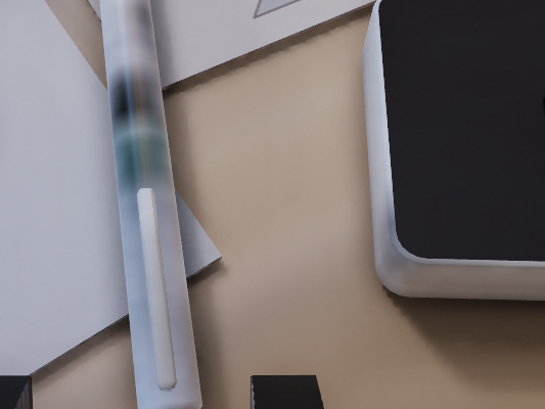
does the surface at (519,15) exceed 7 centimetres in distance from the camera
Reply YES or NO.
YES
Find the distance between the small box at pixel (470,203) and the surface at (156,162).
5.6 centimetres
Is the surface at (372,137) more than 7 centimetres from where the picture was taken? Reply YES or NO.
YES
Estimate how far from the lens the small box at pixel (470,203) is.
15.2 centimetres
Using depth, how far is the surface at (74,259) from the surface at (174,281)?
2.3 centimetres
Say the depth of the surface at (156,162).
15.8 centimetres
